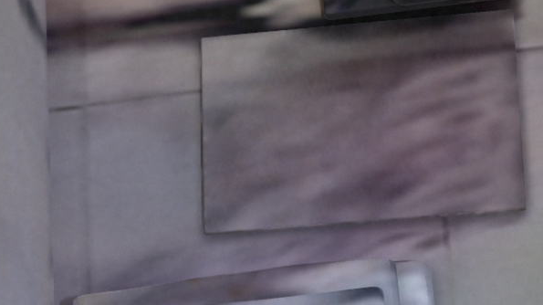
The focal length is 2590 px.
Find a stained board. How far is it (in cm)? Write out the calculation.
Location: (411, 81)
Edges: (202, 134), (520, 109)
Size in the image = √((520 − 202)² + (134 − 109)²) = 319 px
Real size ≈ 35.9 cm
Depth = focal length × real size / size in the image = 2590 × 35.9 / 319 = 291.5 cm
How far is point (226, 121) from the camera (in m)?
2.947
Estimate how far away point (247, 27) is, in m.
2.997
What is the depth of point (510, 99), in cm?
289.1
